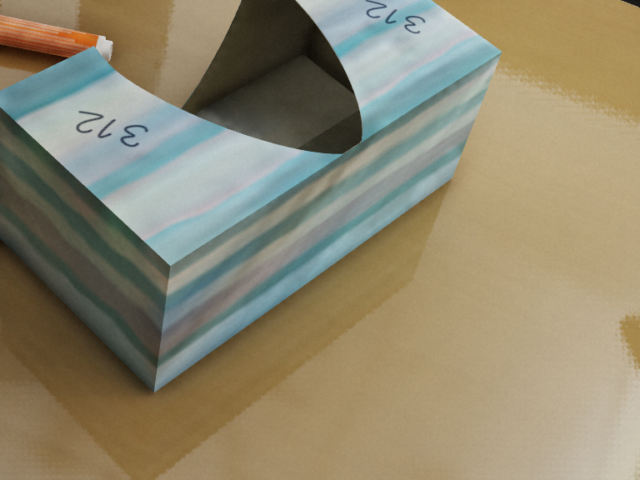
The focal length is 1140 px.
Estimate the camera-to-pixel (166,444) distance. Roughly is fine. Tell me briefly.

The camera is 51 centimetres from pixel (166,444).

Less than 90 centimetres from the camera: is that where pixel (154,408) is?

Yes.

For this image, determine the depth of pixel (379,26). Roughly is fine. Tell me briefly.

I'd say 57 centimetres.

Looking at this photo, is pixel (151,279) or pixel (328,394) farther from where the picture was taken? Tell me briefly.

The more distant is pixel (328,394).

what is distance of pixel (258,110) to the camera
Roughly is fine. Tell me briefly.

Looks like 64 centimetres.

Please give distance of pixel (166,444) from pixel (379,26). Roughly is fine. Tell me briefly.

That's roughly 23 centimetres.

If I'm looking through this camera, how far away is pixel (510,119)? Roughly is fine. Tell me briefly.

Roughly 69 centimetres.

